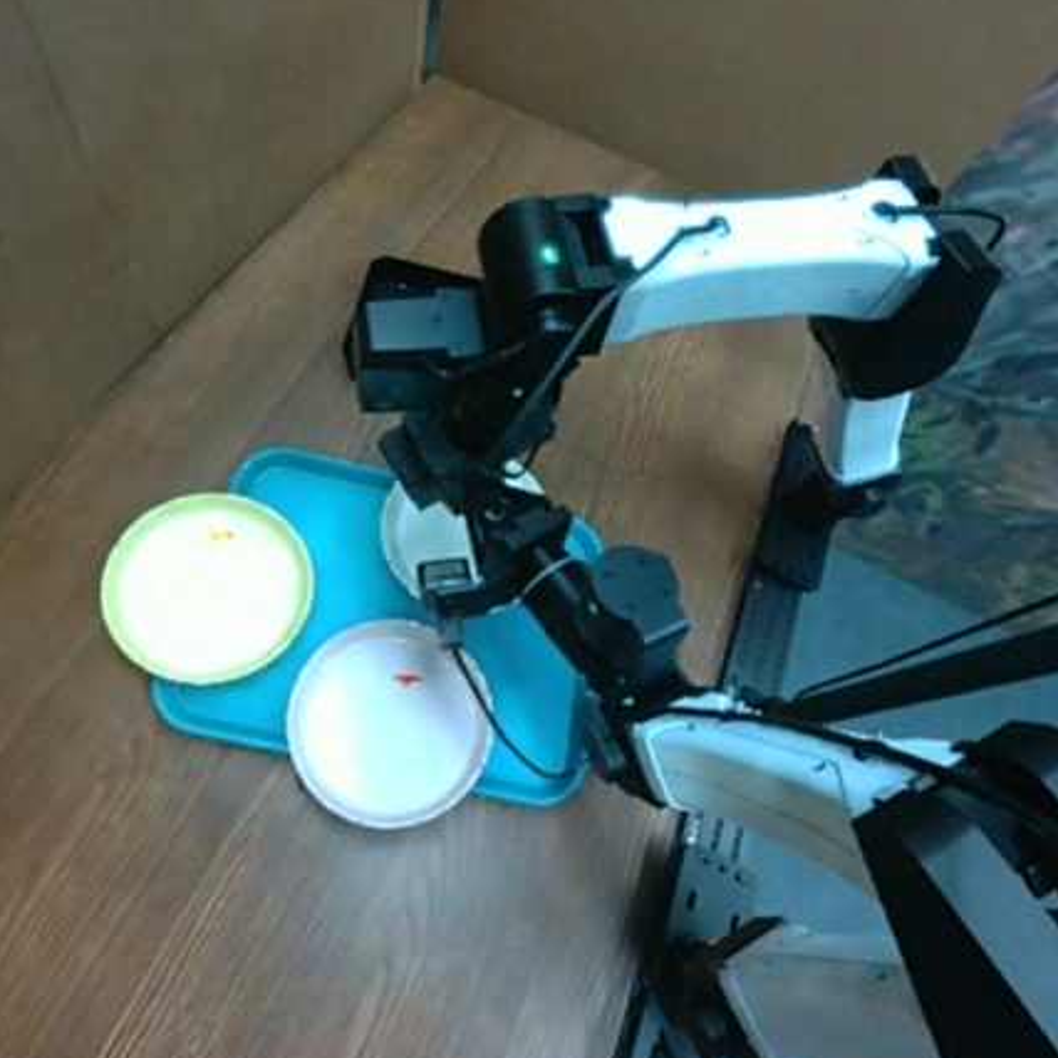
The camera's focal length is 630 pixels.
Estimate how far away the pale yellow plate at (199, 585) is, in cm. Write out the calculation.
True span ≈ 18.5 cm
Opposite edges: (134, 661), (279, 515)
Span in pixels = √((279 − 134)² + (661 − 515)²) = 206 px
Distance = focal length × true span ÷ span in pixels = 630 × 18.5 ÷ 206 = 56.6 cm
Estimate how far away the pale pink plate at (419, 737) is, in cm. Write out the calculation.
True span ≈ 18.3 cm
Opposite edges: (335, 636), (432, 817)
Span in pixels = √((432 − 335)² + (817 − 636)²) = 205 px
Distance = focal length × true span ÷ span in pixels = 630 × 18.3 ÷ 205 = 56.2 cm
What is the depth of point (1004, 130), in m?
0.846
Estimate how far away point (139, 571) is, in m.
0.594
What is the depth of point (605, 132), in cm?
104.7
